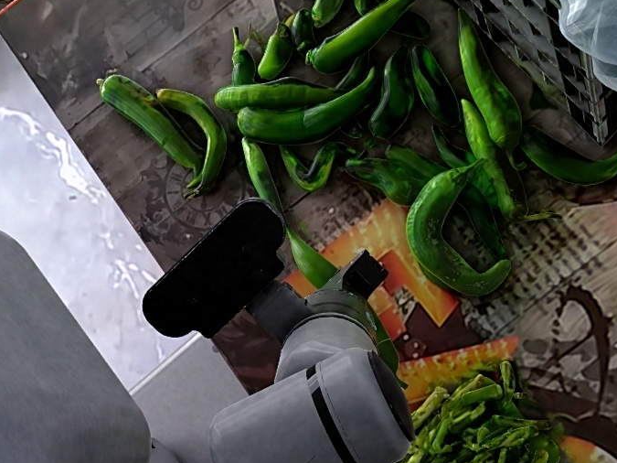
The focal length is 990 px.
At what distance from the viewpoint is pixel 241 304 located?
22.42 inches

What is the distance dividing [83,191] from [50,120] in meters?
0.154

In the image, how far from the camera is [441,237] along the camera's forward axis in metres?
0.790

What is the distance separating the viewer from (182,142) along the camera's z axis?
0.861 m

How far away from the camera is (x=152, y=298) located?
0.570 metres

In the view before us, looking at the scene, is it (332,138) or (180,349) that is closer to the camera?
(332,138)

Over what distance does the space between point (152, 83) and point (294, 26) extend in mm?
143

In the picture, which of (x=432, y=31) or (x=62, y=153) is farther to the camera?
(x=62, y=153)

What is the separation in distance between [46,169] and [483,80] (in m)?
1.129

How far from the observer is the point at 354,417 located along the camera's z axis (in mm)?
426

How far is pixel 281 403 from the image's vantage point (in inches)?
17.24

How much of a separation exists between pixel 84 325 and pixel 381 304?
0.970 m

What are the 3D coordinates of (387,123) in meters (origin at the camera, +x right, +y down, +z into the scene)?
(0.065, -0.088, 0.814)

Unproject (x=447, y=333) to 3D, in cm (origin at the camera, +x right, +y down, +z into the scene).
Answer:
(11.1, 8.2, 78.4)

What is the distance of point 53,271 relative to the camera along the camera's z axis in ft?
5.590

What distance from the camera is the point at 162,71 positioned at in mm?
906
